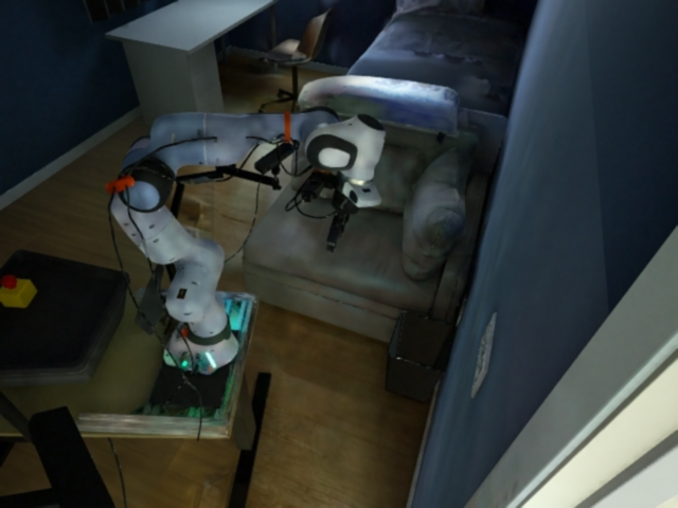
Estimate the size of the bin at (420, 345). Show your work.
Actual size: about 40.4 cm
Edge pixels: (404, 396), (430, 318)
Apparent size = sqrt((430 - 404)^2 + (396 - 318)^2) = 82 px
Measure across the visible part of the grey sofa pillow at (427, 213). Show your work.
Actual size: about 30.5 cm
Edge pixels: (403, 213), (465, 213)
Apparent size = 465 - 403 = 62 px
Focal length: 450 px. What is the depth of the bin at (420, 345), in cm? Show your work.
Depth = focal length * actual size / apparent size = 450 * 40.4 / 82 = 221.7 cm
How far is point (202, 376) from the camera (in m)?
1.35
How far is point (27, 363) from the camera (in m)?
1.22
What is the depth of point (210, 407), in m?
1.29
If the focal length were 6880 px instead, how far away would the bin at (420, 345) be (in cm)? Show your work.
Depth = focal length * actual size / apparent size = 6880 * 40.4 / 82 = 3389.7 cm
